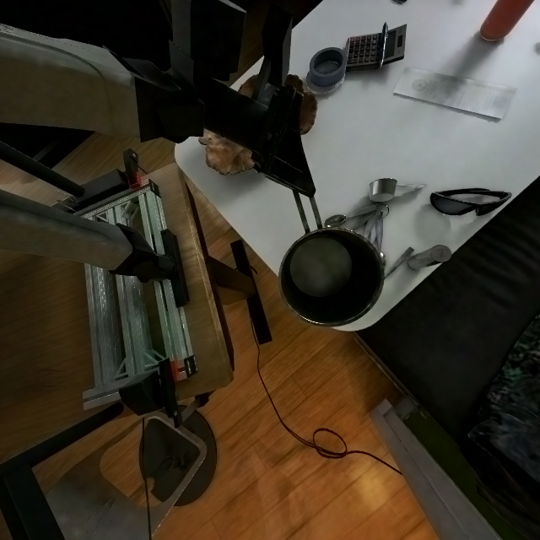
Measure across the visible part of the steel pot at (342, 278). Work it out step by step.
True size ≈ 18.7 cm
Edges: (285, 254), (383, 270)
Size in the image = √((383 − 285)² + (270 − 254)²) = 99 px
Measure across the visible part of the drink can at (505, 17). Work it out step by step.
True size ≈ 6.5 cm
Edges: (492, 7), (515, 24)
Size in the image = √((515 − 492)² + (24 − 7)²) = 29 px
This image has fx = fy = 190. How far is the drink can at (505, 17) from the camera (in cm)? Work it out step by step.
Distance = focal length × true size / size in the image = 190 × 6.5 / 29 = 42.6 cm
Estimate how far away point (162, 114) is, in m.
0.21
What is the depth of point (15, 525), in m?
0.25
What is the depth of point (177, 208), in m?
0.53
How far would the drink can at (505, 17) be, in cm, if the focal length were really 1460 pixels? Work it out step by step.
Distance = focal length × true size / size in the image = 1460 × 6.5 / 29 = 327.2 cm
